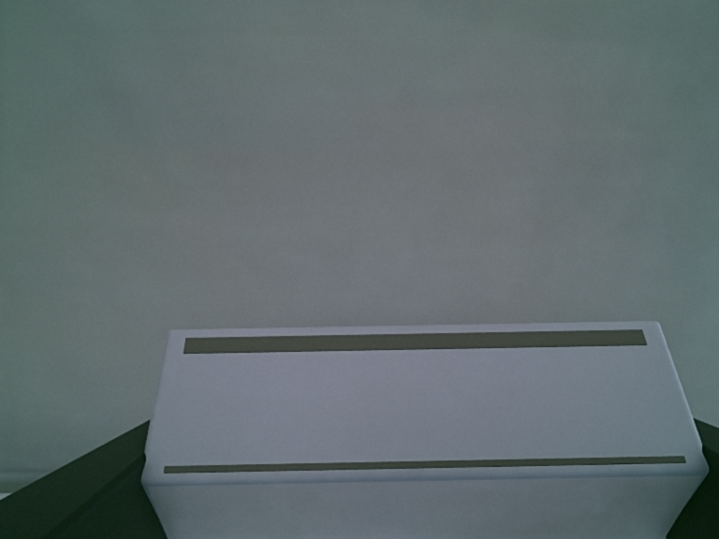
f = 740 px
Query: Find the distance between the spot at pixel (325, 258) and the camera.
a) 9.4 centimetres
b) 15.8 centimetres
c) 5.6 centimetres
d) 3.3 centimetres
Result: b)
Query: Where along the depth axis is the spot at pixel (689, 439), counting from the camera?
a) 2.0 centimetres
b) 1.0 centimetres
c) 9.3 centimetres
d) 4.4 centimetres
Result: c)
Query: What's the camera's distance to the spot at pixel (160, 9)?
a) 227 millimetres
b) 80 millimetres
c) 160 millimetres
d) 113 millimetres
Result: d)
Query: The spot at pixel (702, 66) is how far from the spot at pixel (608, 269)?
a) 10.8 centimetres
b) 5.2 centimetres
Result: b)
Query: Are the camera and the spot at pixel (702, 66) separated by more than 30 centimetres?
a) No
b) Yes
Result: a)
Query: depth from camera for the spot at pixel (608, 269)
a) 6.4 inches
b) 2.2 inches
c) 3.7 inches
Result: a)
